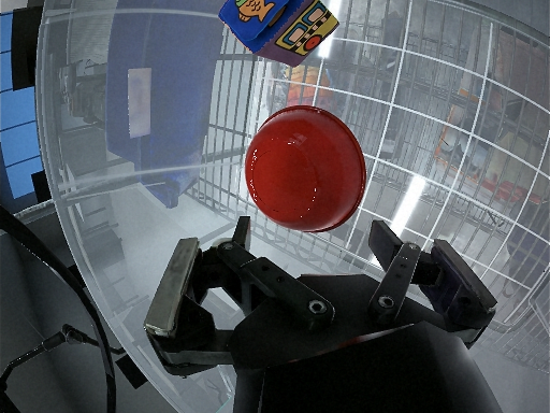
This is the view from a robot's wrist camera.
Report the depth value at the red bowl at (x=286, y=183). Measure in inches.

9.4 inches

I need the actual distance from the red bowl at (x=286, y=183) to the surface at (x=241, y=354), not the on-screen one. Measure in inches.

7.5 inches

what is distance of the surface at (x=262, y=190) to the camera
Measure in inches.

10.2 inches

Is the surface at (x=264, y=155) more in the foreground than the surface at (x=241, y=354)? Write 1 for yes and 0 for no.

0

The surface at (x=316, y=165) vs the surface at (x=200, y=340): is the first one farther from the camera? Write 1 for yes and 0 for no.

1

Quick sanity check: the surface at (x=326, y=340) more than 4.2 inches out from the camera? Write 1 for yes and 0 for no.

0

What distance separates the surface at (x=288, y=337) from the surface at (x=262, y=190)? Measure in inches.

7.9 inches

